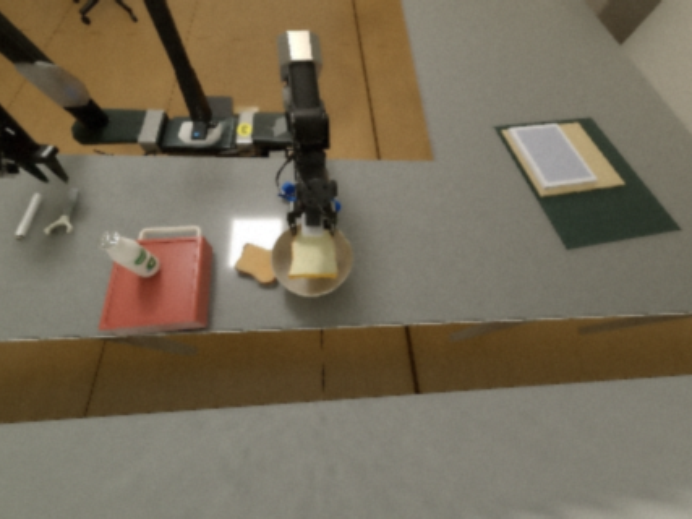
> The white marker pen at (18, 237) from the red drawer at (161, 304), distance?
47.0 centimetres
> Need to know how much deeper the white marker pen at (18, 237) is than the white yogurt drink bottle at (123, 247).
16.0 centimetres
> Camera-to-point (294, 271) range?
58.8 centimetres
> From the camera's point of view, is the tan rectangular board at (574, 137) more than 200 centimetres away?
no
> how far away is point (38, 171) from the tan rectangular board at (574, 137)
168.9 centimetres
